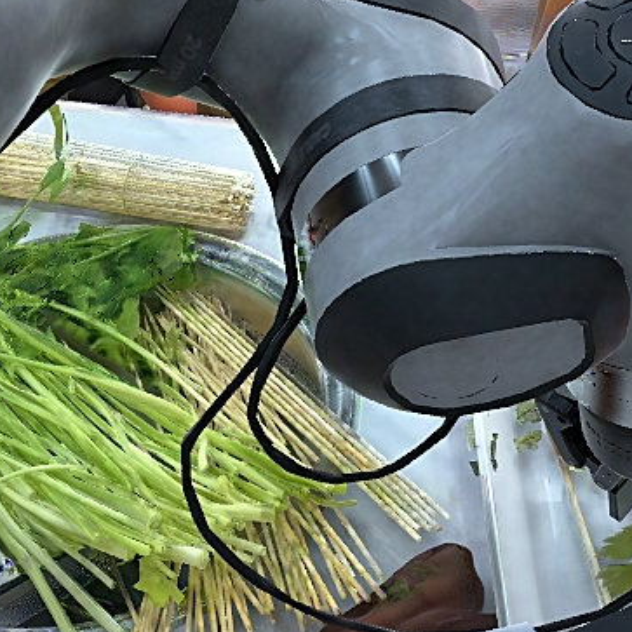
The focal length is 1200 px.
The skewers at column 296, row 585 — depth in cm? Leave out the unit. 70.1
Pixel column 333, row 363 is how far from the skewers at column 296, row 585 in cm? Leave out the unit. 28.5
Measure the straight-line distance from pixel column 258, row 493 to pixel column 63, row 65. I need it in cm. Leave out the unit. 35.4
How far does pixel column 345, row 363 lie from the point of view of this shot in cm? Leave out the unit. 44.9
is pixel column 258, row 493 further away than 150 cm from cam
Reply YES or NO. NO
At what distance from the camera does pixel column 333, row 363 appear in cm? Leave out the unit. 45.5
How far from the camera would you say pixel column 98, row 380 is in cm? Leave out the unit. 79.3
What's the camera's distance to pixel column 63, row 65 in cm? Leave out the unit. 43.6
